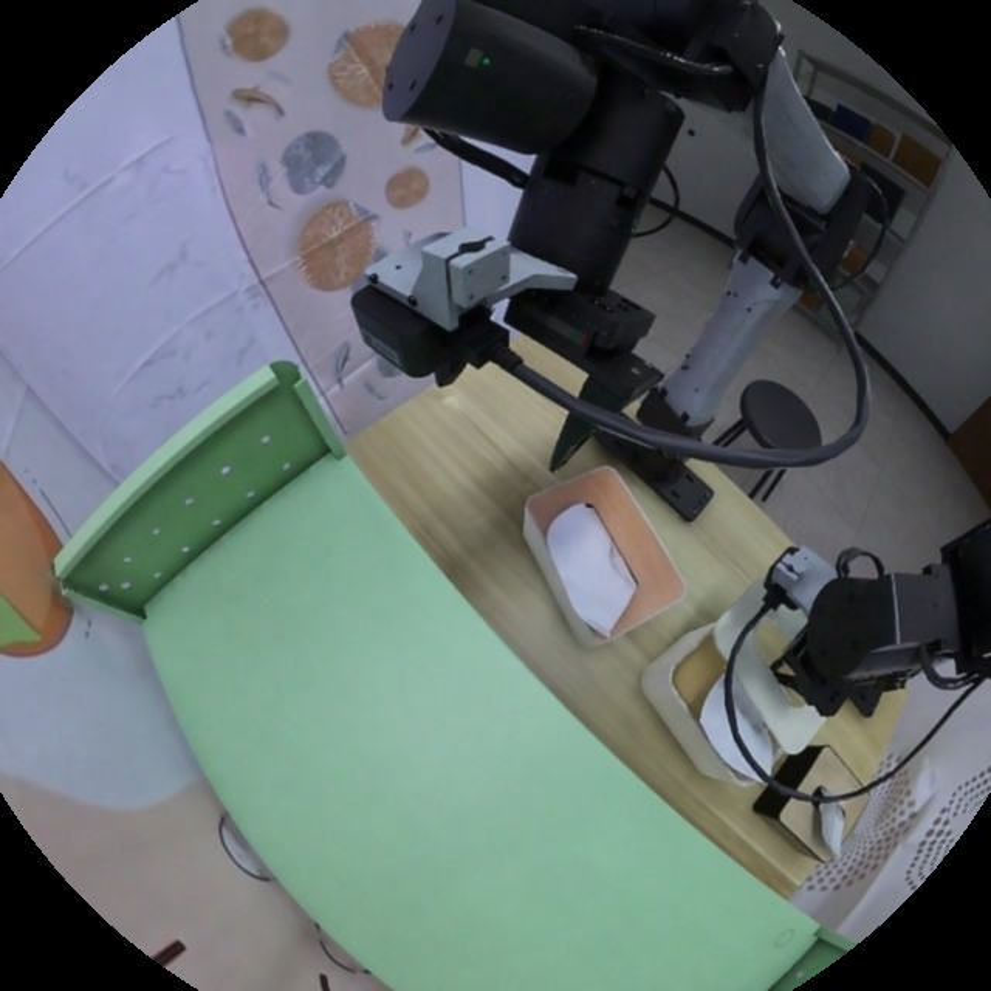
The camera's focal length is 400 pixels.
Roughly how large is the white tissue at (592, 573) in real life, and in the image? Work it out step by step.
Actual size ≈ 12.2 cm
Endpoints: (560, 515), (617, 618)
Size in the image = √((617 − 560)² + (618 − 515)²) = 118 px
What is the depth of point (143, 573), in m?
0.182
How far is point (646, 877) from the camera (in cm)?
12.8
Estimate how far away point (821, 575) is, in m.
0.240
